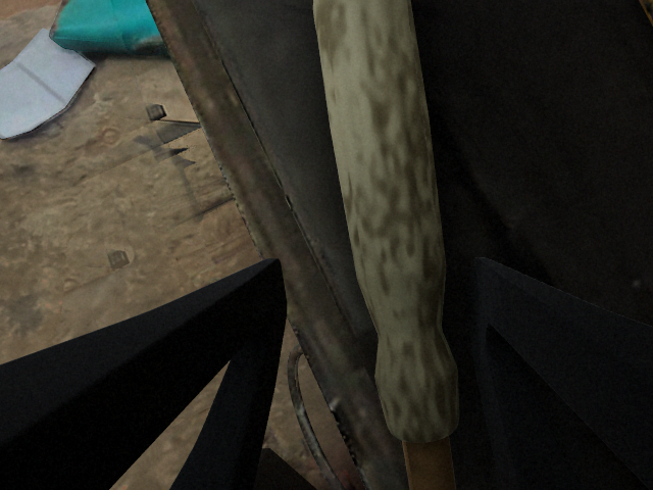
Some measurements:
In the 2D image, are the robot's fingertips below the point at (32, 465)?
No
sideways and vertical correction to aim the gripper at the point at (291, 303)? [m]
Left: 0.03 meters; down: 0.03 meters
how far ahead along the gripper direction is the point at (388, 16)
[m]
0.02 meters
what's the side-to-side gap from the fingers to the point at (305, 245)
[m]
Left: 0.02 meters
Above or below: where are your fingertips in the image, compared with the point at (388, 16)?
Below
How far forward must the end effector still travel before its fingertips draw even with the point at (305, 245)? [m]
0.04 meters
